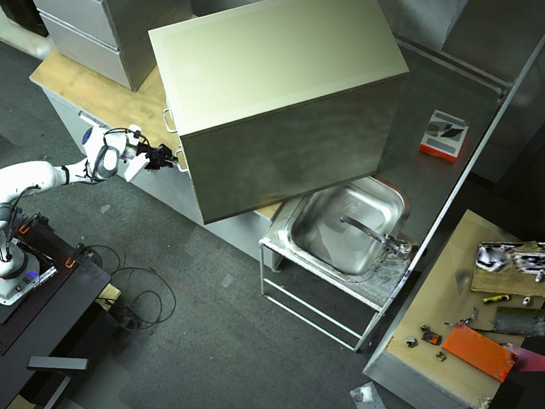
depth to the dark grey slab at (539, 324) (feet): 8
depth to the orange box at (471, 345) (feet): 8
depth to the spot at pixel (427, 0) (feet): 7
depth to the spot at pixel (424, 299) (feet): 9
